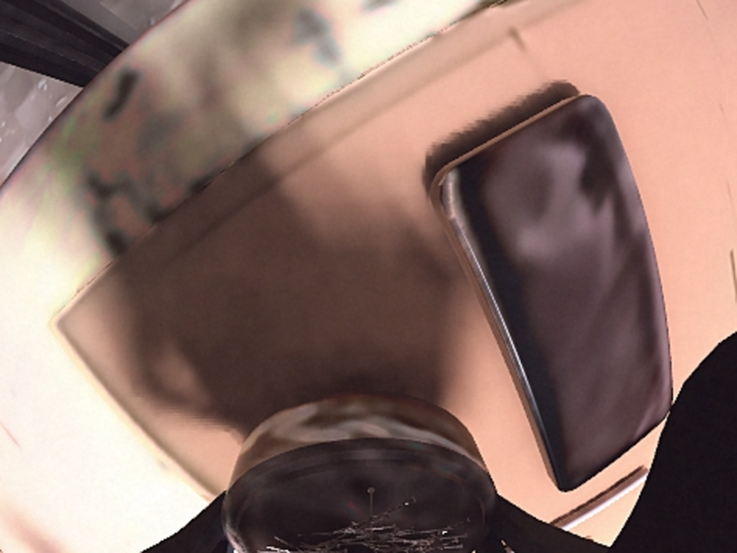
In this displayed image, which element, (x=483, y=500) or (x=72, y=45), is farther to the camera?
(x=72, y=45)

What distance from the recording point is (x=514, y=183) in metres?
0.112

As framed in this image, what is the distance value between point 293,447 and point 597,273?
11.6 centimetres

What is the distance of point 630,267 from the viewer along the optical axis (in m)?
0.125

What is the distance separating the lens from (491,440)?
0.504 feet

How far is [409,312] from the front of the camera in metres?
0.134

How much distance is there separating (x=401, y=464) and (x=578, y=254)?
9.1 cm

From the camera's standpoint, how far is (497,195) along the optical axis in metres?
0.112

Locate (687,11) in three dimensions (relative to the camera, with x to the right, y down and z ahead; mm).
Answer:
(176, -133, 116)

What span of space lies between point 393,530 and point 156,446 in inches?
4.38

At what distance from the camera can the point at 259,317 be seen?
0.424 feet

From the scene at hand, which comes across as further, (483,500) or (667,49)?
(667,49)

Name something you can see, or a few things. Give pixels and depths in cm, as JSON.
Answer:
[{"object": "dark rounded rectangular block", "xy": [585, 231], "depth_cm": 11.9}, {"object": "short round container", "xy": [404, 496], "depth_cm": 8.7}]

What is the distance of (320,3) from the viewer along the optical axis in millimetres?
107

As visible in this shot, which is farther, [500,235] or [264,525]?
[500,235]

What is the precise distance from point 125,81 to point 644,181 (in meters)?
0.214

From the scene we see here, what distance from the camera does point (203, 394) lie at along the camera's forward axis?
0.442 ft

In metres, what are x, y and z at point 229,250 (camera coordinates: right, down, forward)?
(-0.047, -0.009, 0.123)
